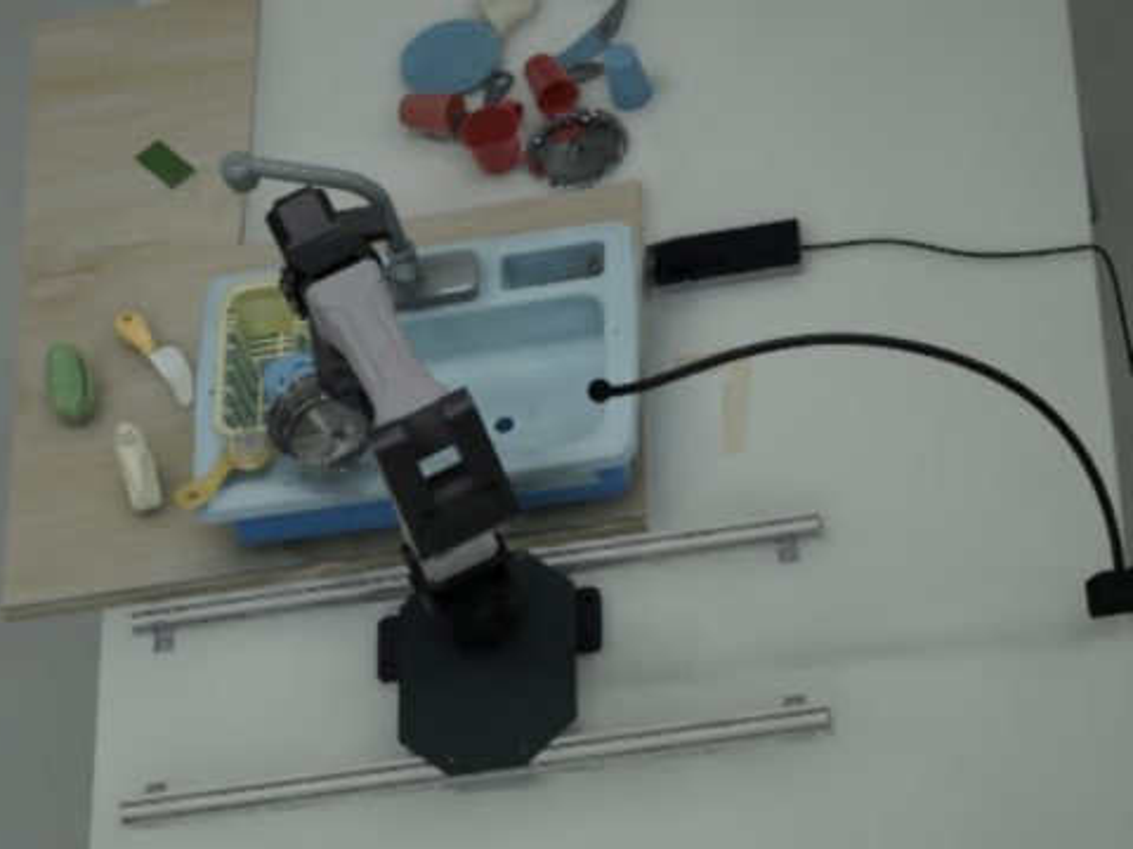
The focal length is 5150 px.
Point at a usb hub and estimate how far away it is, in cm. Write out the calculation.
Location: (697, 255)
Endpoints: (647, 270), (799, 246)
Size in pixels = sqrt((799 - 647)**2 + (270 - 246)**2) = 154 px
True size ~ 14.1 cm
Distance = focal length * true size / size in pixels = 5150 * 14.1 / 154 = 471.5 cm
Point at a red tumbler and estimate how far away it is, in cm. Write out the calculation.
Location: (435, 116)
Endpoints: (399, 102), (460, 117)
Size in pixels = sqrt((460 - 399)**2 + (117 - 102)**2) = 63 px
True size ~ 6.0 cm
Distance = focal length * true size / size in pixels = 5150 * 6.0 / 63 = 490.5 cm
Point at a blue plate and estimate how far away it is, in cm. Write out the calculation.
Location: (421, 64)
Endpoints: (401, 56), (499, 56)
Size in pixels = 499 - 401 = 98 px
True size ~ 9.8 cm
Distance = focal length * true size / size in pixels = 5150 * 9.8 / 98 = 515.0 cm
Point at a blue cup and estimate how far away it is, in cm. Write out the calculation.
Location: (617, 60)
Endpoints: (615, 45), (636, 108)
Size in pixels = sqrt((636 - 615)**2 + (108 - 45)**2) = 66 px
True size ~ 6.4 cm
Distance = focal length * true size / size in pixels = 5150 * 6.4 / 66 = 499.4 cm
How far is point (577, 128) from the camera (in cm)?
483.7
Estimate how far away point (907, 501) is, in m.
4.46
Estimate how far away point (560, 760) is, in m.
4.37
